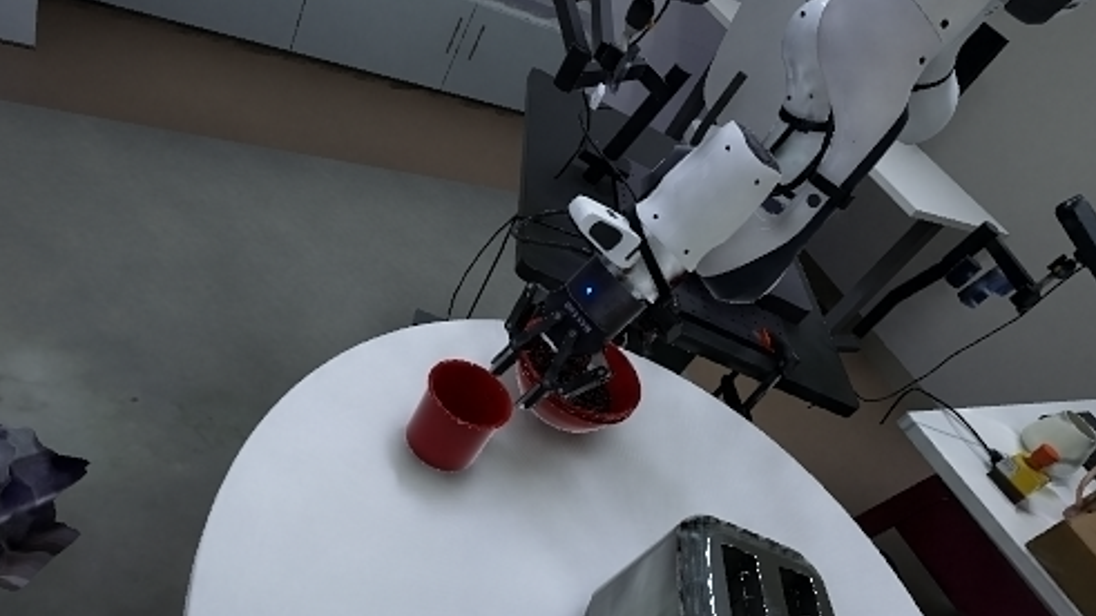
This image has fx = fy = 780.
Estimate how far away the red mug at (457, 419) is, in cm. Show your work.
Actual size ≈ 11.5 cm
Edges: (433, 468), (483, 368)
Size in the image = √((483 - 433)² + (468 - 368)²) = 112 px
Distance from the camera = focal length · actual size / size in the image = 780 · 11.5 / 112 = 80.1 cm
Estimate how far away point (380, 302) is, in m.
2.134
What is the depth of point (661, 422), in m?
1.054
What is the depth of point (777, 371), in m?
1.186
